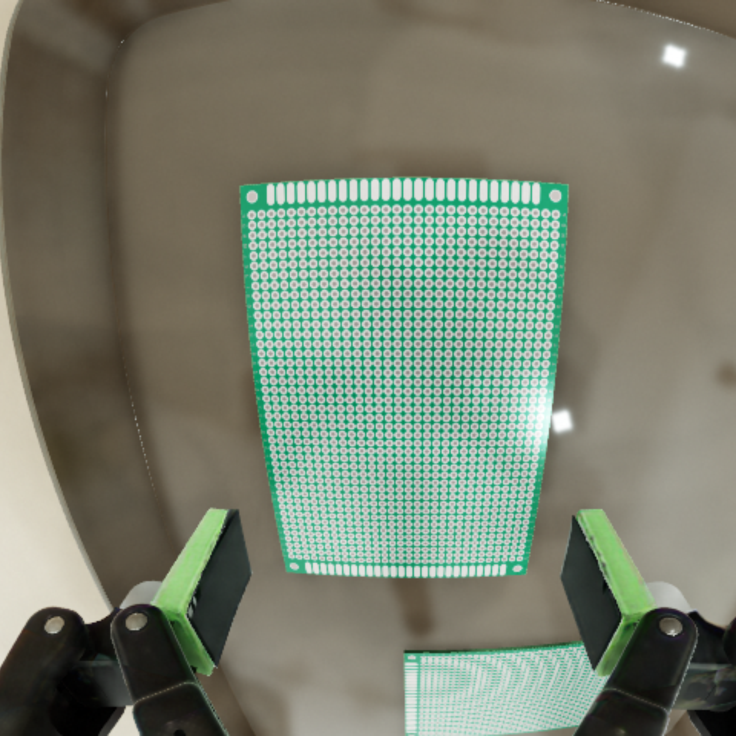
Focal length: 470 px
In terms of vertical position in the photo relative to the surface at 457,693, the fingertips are further up.
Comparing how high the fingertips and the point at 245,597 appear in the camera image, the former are higher.
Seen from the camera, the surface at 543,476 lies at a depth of 5 inches.
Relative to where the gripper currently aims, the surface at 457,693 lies 1 inch to the right and 4 inches down.
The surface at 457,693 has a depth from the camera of 7 inches.
